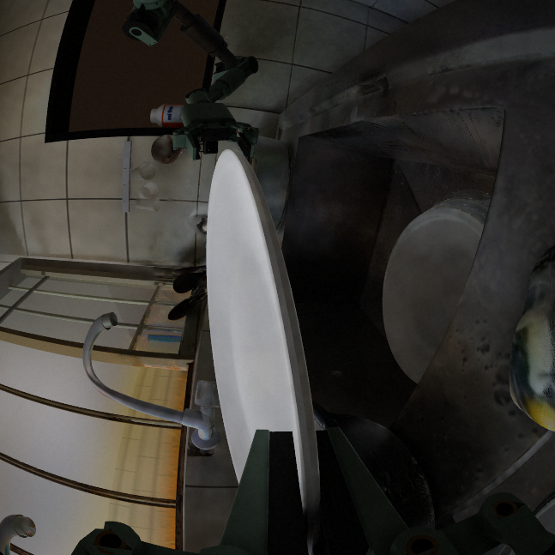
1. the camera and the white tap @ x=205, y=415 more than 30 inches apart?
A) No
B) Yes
A) No
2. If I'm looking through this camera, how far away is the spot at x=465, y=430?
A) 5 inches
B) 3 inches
A) 5 inches
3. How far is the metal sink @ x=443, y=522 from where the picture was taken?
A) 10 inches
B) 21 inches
A) 10 inches
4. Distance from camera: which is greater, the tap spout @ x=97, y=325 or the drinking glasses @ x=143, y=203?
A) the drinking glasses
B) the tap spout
A) the drinking glasses
